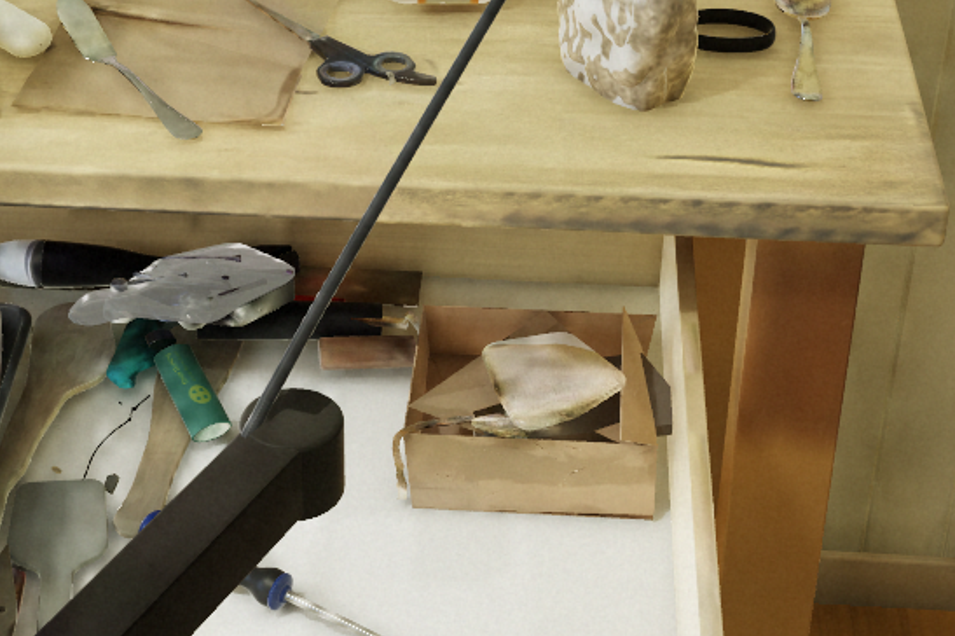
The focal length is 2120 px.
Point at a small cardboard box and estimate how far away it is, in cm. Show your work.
Position in the image: (577, 430)
Endpoints: (406, 401), (671, 415)
Apparent size = √((671 - 406)² + (415 - 401)²) = 265 px
Real size ≈ 16.0 cm
Depth = focal length × real size / apparent size = 2120 × 16.0 / 265 = 128.0 cm
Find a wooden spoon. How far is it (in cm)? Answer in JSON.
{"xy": [88, 348], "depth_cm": 138.5}
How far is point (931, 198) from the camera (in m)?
1.167
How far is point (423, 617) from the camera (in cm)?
117.7
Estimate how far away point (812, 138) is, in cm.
122.7
